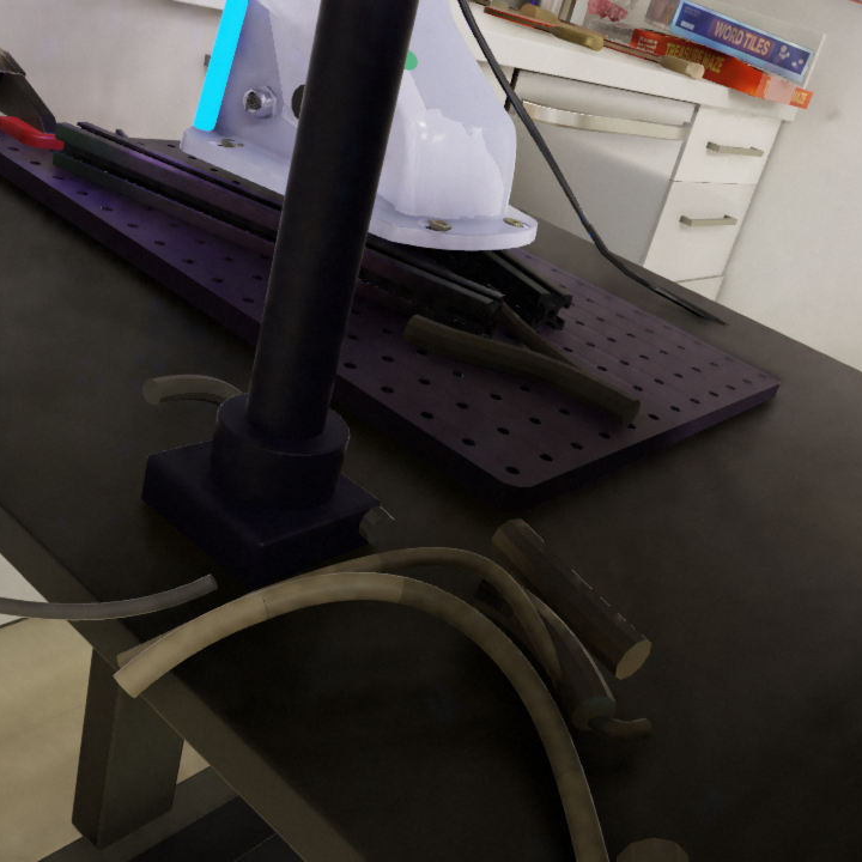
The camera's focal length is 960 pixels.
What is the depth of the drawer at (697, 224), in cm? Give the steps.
Actual size ≈ 22.6 cm
Opposite edges: (678, 280), (712, 183)
Apparent size = √((712 − 678)² + (280 − 183)²) = 103 px
Depth = focal length × actual size / apparent size = 960 × 22.6 / 103 = 210.6 cm
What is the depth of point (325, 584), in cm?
26.9
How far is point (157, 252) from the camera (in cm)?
49.5
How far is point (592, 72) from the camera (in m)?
1.489
